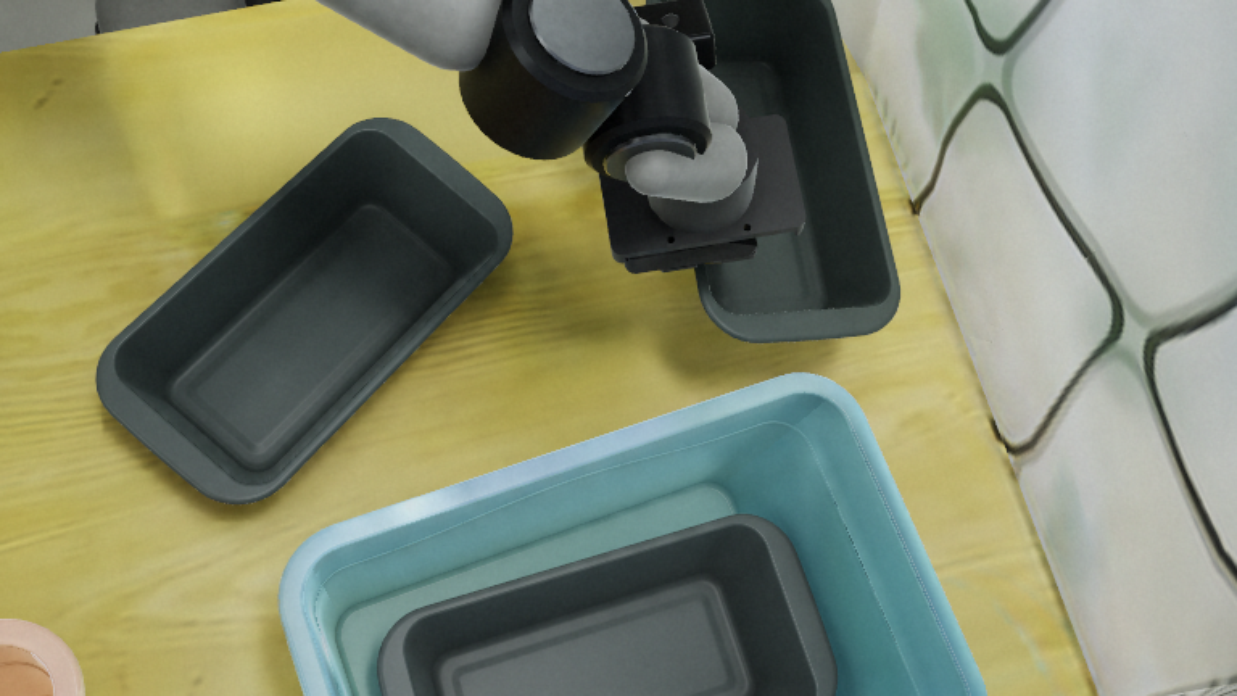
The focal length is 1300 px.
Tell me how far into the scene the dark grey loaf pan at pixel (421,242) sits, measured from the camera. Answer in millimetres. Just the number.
864
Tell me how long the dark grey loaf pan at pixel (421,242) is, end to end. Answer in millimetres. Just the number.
255
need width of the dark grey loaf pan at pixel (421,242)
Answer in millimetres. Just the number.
131
